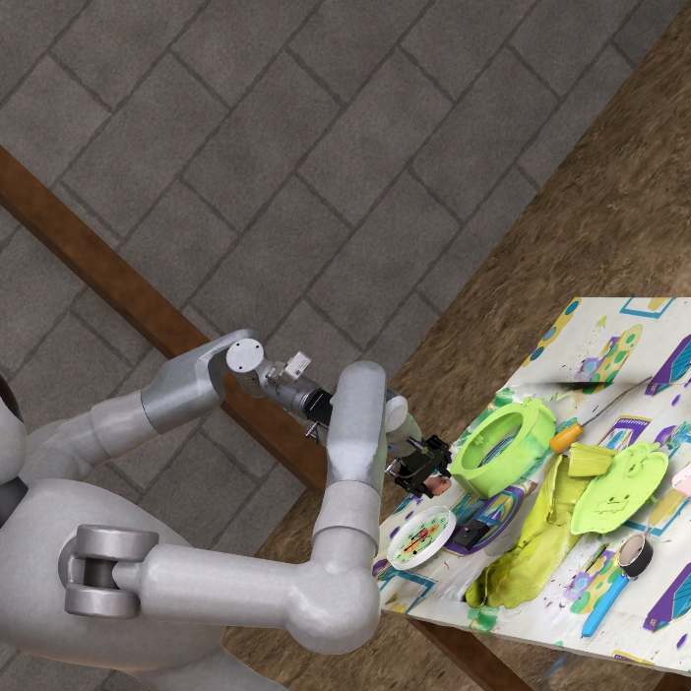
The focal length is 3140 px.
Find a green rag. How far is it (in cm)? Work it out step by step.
Location: (537, 561)
Edges: (493, 608), (604, 447)
Size in pixels = √((604 − 493)² + (608 − 447)²) = 196 px
True size ≈ 27.3 cm
Depth = focal length × true size ÷ size in pixels = 3140 × 27.3 ÷ 196 = 437.4 cm
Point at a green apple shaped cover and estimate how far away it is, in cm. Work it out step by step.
Location: (629, 473)
Edges: (569, 524), (667, 456)
Size in pixels = √((667 − 569)² + (524 − 456)²) = 119 px
True size ≈ 16.8 cm
Depth = focal length × true size ÷ size in pixels = 3140 × 16.8 ÷ 119 = 443.3 cm
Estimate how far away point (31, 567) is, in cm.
413.6
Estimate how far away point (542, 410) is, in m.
4.688
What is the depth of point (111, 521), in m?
4.151
